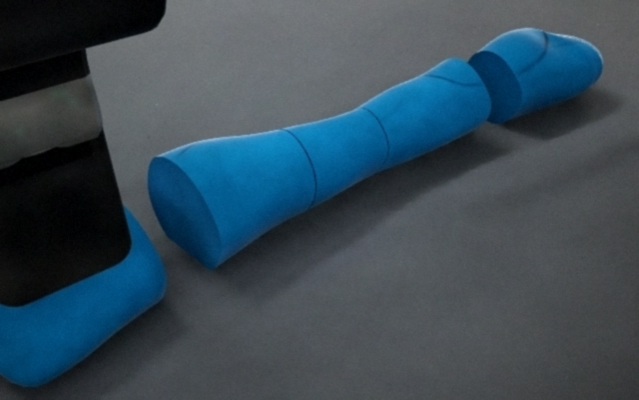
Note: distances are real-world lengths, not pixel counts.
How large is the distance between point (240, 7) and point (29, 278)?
258 millimetres

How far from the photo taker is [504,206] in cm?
18.0

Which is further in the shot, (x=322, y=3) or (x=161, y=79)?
(x=322, y=3)

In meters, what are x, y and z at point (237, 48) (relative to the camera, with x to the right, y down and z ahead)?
(-0.037, -0.068, 0.282)

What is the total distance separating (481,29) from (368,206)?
0.148 metres

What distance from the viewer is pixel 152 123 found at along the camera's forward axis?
0.228m

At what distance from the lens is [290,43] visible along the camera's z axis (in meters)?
0.284

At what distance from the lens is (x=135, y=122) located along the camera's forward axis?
0.751 feet

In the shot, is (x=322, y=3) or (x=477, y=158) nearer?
(x=477, y=158)

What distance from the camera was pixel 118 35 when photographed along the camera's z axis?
0.199 feet

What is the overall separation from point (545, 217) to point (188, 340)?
0.103 meters

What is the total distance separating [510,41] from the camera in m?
0.210

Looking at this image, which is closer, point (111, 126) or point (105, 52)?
point (111, 126)

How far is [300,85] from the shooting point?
24.9 cm

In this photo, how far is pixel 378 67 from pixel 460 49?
0.132ft

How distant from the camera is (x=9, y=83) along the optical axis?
6.8 cm

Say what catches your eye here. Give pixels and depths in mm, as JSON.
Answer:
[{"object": "blue rounded block", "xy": [528, 69], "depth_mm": 206}]

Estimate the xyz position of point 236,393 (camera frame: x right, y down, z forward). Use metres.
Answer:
(-0.018, 0.041, 0.131)
